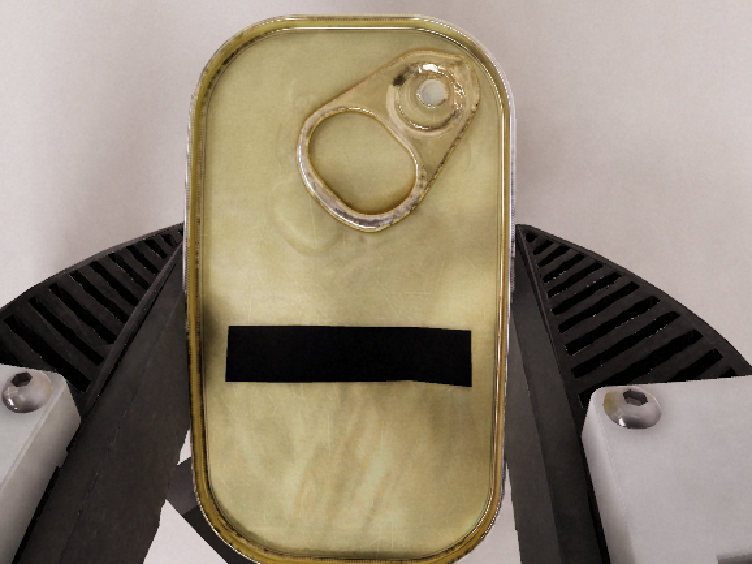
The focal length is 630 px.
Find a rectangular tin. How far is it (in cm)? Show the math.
Pixel: (316, 327)
Edge pixels: (185, 295), (513, 295)
Apparent span = 513 − 185 = 328 px
Physical span ≈ 5.7 cm
Depth = focal length × physical span ÷ apparent span = 630 × 5.7 ÷ 328 = 10.9 cm
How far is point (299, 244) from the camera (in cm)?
10.4
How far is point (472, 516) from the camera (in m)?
0.103
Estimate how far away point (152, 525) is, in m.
0.078
